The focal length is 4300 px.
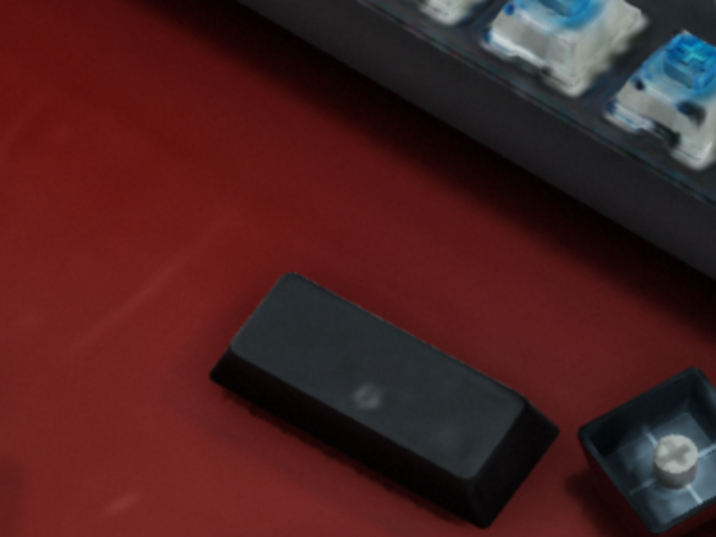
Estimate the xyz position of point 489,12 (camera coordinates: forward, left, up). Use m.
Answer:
(0.547, -0.017, 0.033)

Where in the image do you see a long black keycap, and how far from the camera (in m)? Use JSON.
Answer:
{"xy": [384, 421], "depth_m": 0.529}

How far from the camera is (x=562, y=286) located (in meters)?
0.550

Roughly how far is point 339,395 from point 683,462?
0.043m

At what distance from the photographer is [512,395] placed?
1.738 ft

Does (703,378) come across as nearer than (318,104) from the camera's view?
Yes

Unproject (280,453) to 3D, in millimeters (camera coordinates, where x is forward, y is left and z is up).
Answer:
(536, 10, -23)

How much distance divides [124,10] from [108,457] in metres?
0.071

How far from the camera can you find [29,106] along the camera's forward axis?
56.8cm

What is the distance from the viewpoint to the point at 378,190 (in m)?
0.559

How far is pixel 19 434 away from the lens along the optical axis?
0.538 m

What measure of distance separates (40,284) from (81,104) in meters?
0.029

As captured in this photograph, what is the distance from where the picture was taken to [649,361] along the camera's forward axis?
1.781 ft

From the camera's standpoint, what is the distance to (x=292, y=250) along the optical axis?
0.554 metres

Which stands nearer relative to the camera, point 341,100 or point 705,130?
point 705,130

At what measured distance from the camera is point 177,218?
557 millimetres
